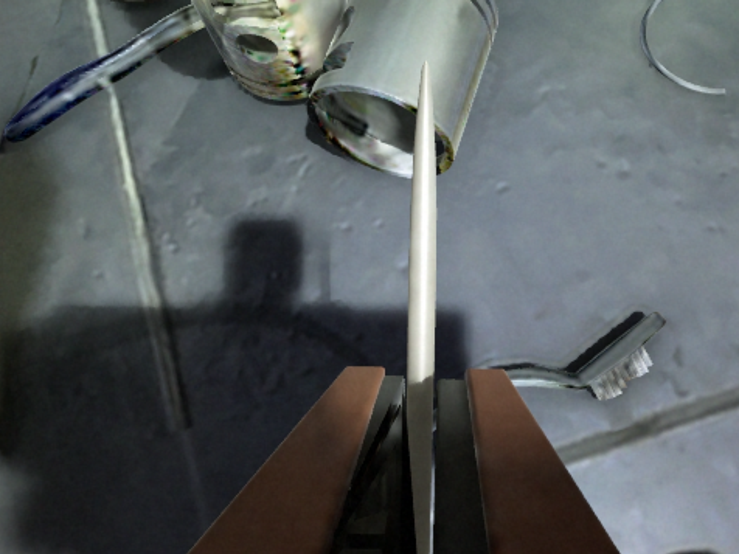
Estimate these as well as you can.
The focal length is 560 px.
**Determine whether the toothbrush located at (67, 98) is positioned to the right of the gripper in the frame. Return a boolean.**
False

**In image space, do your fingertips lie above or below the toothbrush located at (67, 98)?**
The fingertips appear below the toothbrush located at (67, 98) in the picture.

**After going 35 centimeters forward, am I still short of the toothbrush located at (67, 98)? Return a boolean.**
False

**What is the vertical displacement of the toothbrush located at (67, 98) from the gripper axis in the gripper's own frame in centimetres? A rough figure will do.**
The up/down move of the end effector in its own frame that lines it up with the toothbrush located at (67, 98) is 7 centimeters up.

